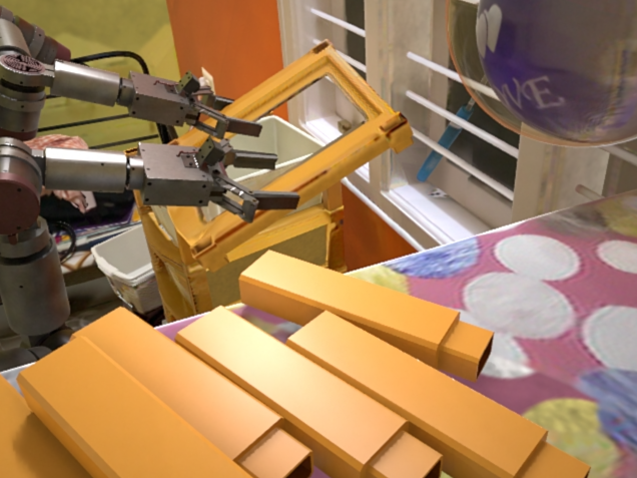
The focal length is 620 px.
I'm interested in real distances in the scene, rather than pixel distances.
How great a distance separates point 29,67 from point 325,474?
2.520ft

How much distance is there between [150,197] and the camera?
73.5cm

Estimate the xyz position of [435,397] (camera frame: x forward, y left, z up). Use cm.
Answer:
(27.5, -5.2, -7.0)

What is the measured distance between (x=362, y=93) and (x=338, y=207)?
37.2 centimetres

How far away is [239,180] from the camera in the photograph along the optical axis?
1.11 meters

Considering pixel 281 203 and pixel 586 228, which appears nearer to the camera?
pixel 586 228

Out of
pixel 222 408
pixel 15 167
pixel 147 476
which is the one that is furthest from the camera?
pixel 15 167

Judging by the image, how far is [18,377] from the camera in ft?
0.86

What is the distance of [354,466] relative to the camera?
0.25 m

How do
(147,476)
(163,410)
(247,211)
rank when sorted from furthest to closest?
(247,211)
(163,410)
(147,476)

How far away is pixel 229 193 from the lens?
1.11m

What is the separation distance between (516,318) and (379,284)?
0.08 m

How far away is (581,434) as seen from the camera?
0.934 ft

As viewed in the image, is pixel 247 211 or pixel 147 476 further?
pixel 247 211

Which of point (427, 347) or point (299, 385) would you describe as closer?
point (299, 385)

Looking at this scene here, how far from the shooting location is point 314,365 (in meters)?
0.29

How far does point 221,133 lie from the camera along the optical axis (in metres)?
0.94

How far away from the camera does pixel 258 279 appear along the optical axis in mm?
354

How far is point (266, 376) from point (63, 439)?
9.0cm

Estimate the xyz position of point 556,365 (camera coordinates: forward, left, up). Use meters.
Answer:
(0.322, -0.122, -0.065)

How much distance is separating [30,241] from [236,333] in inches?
18.18

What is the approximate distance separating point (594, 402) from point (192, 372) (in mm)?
193

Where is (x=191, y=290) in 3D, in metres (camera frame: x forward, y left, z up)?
(1.124, 0.232, -0.093)
